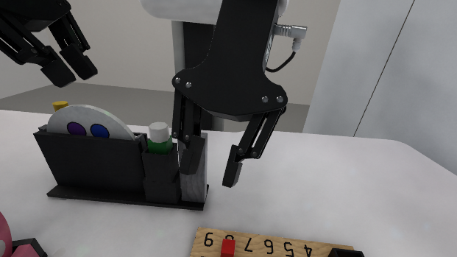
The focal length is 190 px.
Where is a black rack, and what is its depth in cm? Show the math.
Position in the image: (148, 185)
Edges: (47, 163), (206, 171)
Apparent size = √((206 - 47)² + (171 - 163)²) = 159 px
Actual size ≈ 19.4 cm
Distance from the camera = focal length · actual size / apparent size = 190 · 19.4 / 159 = 23.2 cm
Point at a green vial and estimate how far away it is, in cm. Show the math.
Position in the image: (156, 136)
Edges: (160, 122), (160, 153)
Apparent size = 153 - 122 = 31 px
Actual size ≈ 3.4 cm
Distance from the camera = focal length · actual size / apparent size = 190 · 3.4 / 31 = 20.8 cm
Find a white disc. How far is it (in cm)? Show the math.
Position in the image: (71, 116)
Edges: (50, 116), (124, 124)
Apparent size = √((124 - 50)² + (124 - 116)²) = 74 px
Actual size ≈ 7.8 cm
Distance from the camera = focal length · actual size / apparent size = 190 · 7.8 / 74 = 20.0 cm
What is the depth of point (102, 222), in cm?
21.9
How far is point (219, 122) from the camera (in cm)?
73.9
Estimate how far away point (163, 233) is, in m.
0.21
